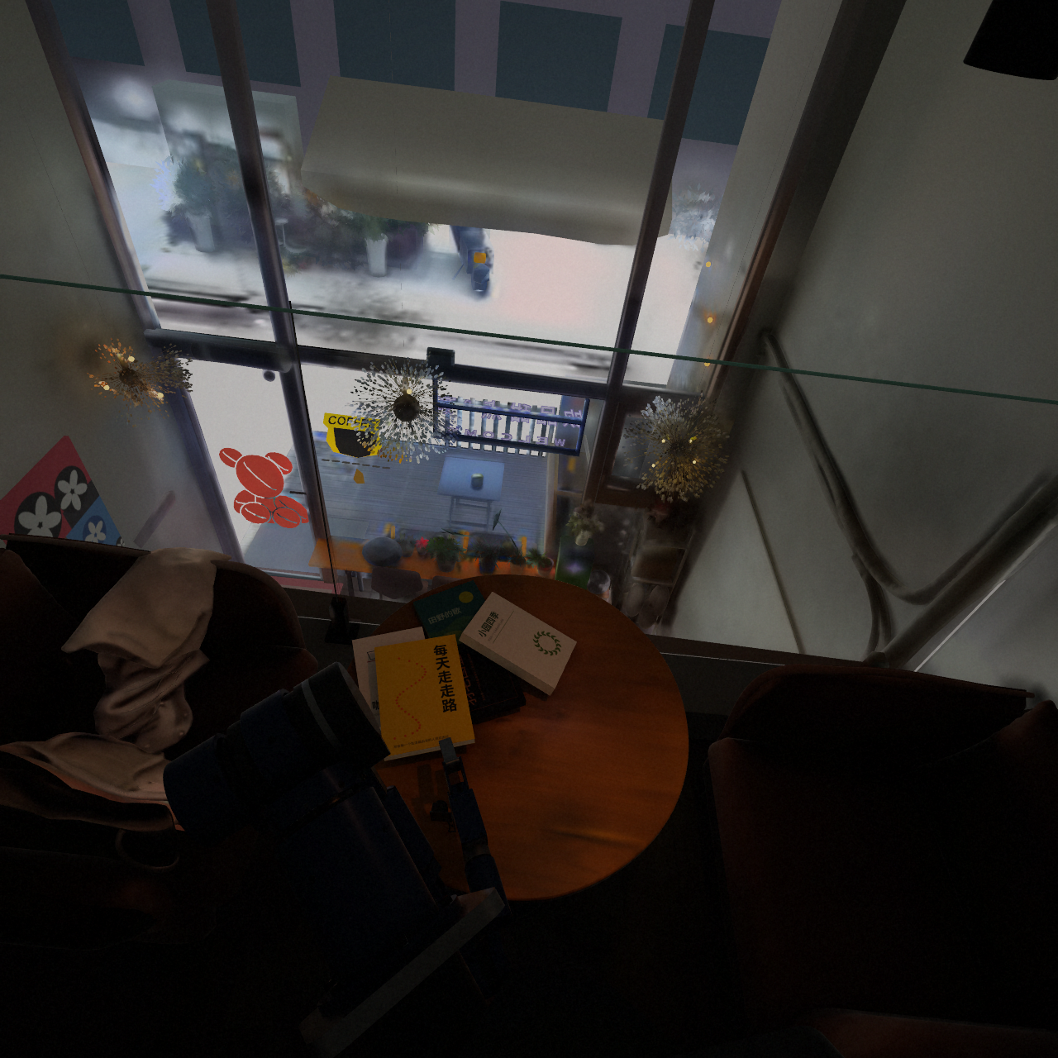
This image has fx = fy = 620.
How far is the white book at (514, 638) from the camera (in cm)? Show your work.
Physical span ~ 21.6 cm
Edges: (475, 615), (564, 669)
Span in pixels = sqrt((564 - 475)**2 + (669 - 615)**2) = 104 px
Depth = focal length * physical span / span in pixels = 620 * 21.6 / 104 = 128.8 cm
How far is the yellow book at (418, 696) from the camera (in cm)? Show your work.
Physical span ~ 16.3 cm
Edges: (379, 704), (465, 688)
Span in pixels = sqrt((465 - 379)**2 + (704 - 688)**2) = 87 px
Depth = focal length * physical span / span in pixels = 620 * 16.3 / 87 = 116.2 cm
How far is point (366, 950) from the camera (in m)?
0.47
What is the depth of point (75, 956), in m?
1.48
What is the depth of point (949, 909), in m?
1.36
